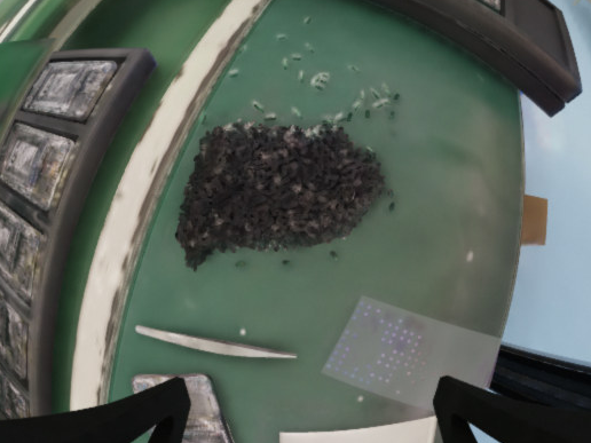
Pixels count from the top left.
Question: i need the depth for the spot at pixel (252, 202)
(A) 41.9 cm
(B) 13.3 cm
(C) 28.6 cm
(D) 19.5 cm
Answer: D

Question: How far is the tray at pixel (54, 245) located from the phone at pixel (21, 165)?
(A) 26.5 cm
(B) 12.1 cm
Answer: B

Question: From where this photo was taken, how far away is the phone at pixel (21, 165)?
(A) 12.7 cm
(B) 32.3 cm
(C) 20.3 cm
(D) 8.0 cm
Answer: C

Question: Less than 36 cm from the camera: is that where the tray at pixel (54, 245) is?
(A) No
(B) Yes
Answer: B

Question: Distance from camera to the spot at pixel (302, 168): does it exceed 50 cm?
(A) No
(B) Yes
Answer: A

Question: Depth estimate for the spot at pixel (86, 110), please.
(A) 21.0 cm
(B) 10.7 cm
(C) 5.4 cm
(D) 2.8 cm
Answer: A

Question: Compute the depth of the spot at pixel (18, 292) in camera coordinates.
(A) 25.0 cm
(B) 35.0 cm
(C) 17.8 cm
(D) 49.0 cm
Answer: C

